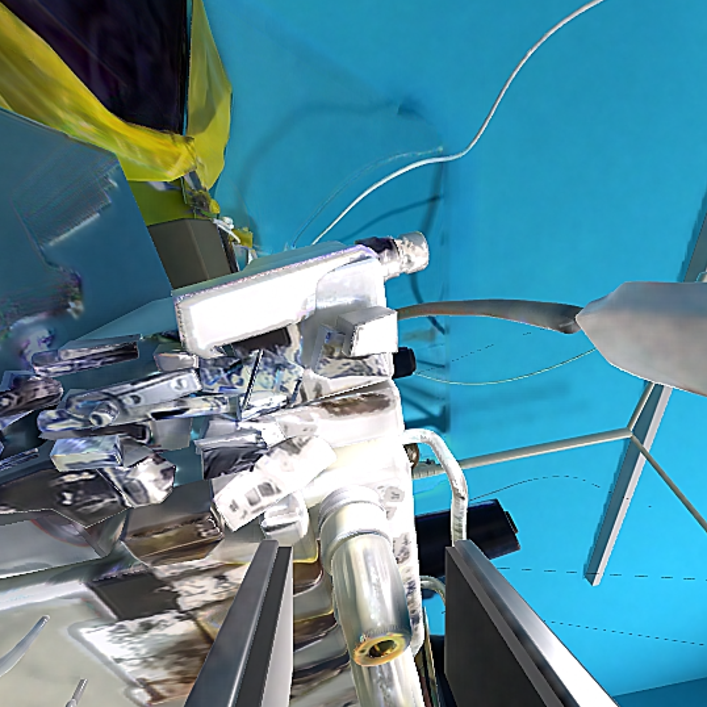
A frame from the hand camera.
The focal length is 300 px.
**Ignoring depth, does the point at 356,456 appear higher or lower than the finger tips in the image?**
The point at 356,456 is higher in the image.

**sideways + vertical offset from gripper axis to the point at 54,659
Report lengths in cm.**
The gripper should go 10.0 cm to the left and 4.5 cm down.

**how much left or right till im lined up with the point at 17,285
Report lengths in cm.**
Maybe 9.7 cm to the left.

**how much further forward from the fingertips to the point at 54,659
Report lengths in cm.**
Around 3.3 cm forward.

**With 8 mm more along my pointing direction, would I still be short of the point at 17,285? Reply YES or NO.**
YES

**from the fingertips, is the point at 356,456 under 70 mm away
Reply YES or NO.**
YES

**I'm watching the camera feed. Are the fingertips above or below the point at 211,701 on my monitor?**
In the image, the fingertips are above the point at 211,701.

